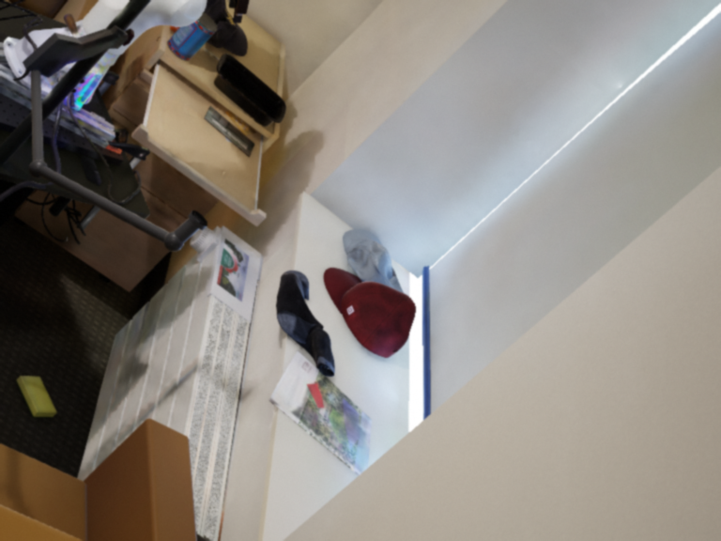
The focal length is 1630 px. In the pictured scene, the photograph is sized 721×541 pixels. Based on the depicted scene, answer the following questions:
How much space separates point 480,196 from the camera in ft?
13.331

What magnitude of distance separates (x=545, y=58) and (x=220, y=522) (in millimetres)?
1382

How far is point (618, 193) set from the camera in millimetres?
3573

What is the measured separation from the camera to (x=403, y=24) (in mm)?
4325

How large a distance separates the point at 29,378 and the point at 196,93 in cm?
84.1

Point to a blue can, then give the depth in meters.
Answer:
[196, 32], 4.136 meters

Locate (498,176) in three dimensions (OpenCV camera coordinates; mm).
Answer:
(340, -233, 4030)

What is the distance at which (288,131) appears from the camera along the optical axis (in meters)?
4.585

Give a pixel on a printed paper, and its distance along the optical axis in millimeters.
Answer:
(305,405), 3394 millimeters

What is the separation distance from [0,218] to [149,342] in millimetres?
469

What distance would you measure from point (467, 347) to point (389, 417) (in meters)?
0.253

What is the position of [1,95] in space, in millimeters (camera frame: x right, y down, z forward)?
(-748, -365, 3395)

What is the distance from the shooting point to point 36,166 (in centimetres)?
277.7

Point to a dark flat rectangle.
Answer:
[211,117]

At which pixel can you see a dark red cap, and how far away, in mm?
(371, 306), 3753 mm

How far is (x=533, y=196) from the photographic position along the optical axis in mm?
3918

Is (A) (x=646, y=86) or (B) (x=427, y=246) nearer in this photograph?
(A) (x=646, y=86)

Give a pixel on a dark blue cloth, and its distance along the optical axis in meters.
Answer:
(316, 340), 3.510 meters

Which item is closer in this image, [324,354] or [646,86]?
[324,354]

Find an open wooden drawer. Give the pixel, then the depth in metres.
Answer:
(176,146), 3.938 metres

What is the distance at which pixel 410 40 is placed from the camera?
4186 millimetres

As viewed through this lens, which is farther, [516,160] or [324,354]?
[516,160]

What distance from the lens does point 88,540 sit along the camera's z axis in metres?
3.093
